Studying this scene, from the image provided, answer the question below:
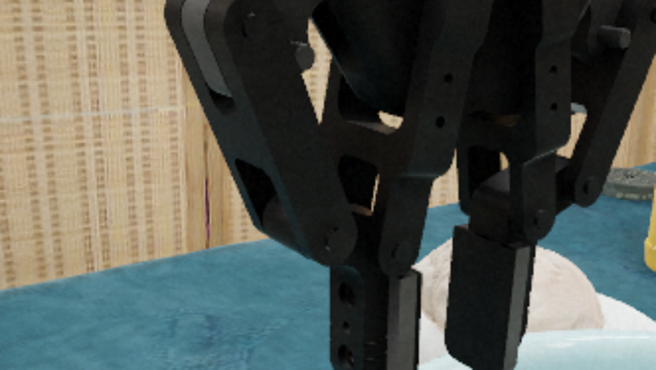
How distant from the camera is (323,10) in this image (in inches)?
7.53

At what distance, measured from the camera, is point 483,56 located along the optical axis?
0.20 meters

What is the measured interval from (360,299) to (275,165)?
0.05 m

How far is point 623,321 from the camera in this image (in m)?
0.60

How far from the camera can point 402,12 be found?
183 millimetres

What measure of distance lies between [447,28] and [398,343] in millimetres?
73

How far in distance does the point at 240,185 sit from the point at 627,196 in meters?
0.82

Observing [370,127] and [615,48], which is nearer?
[370,127]

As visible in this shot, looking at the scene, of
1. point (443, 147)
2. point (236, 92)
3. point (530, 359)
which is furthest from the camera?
point (530, 359)

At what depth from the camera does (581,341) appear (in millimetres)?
396

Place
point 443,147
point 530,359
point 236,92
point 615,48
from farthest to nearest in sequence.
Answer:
point 530,359, point 615,48, point 443,147, point 236,92

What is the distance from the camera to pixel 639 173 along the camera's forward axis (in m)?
0.99

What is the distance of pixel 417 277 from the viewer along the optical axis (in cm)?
20.4

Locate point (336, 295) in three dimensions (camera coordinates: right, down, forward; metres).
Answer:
(0.002, 0.026, 0.211)

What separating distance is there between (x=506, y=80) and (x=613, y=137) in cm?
4.5

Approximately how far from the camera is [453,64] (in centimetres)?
18.7

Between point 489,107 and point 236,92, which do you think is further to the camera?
point 489,107

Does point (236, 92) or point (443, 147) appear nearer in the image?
point (236, 92)

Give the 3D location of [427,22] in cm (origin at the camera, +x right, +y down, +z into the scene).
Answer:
(2.0, -3.3, 18.4)

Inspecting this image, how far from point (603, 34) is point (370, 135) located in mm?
74

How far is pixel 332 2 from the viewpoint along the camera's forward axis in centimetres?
17.9

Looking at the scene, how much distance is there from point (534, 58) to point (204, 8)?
7.7 cm

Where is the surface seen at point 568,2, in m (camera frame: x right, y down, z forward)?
(0.054, -0.041, 0.198)
